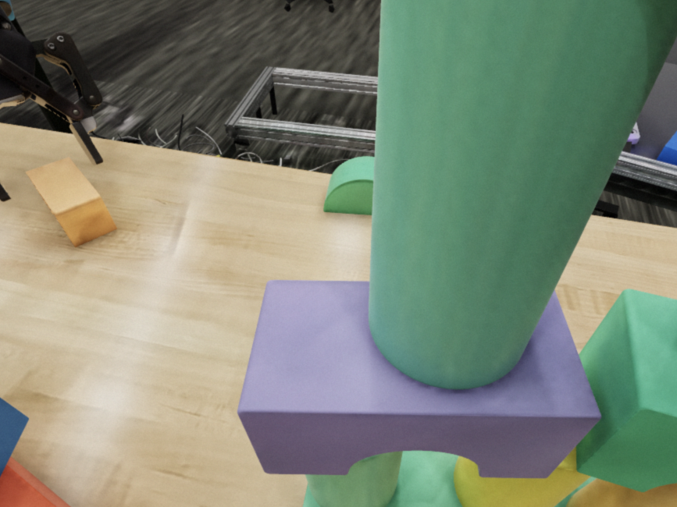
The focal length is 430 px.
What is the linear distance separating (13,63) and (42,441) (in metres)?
0.287

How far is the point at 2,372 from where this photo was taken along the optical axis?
0.309m

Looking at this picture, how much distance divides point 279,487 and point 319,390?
195mm

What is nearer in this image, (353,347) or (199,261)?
(353,347)

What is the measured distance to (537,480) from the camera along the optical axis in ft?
0.405

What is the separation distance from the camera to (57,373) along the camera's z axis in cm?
30.7

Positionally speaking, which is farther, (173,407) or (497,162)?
(173,407)

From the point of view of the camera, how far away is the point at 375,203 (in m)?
0.075

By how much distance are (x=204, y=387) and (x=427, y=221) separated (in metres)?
0.272

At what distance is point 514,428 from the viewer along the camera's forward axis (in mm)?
90

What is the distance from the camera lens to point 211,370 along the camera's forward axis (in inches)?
12.04

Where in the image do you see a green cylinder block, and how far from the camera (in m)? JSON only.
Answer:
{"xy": [461, 69], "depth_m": 0.048}

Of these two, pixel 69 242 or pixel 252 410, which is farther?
pixel 69 242

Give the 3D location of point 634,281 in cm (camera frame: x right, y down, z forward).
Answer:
(25.1, 2.4, 35.3)

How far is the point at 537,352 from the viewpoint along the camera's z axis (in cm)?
9.6

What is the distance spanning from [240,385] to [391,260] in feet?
0.822

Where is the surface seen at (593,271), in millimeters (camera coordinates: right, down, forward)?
(221, 15, 362)

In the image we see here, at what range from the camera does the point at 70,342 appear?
0.325m
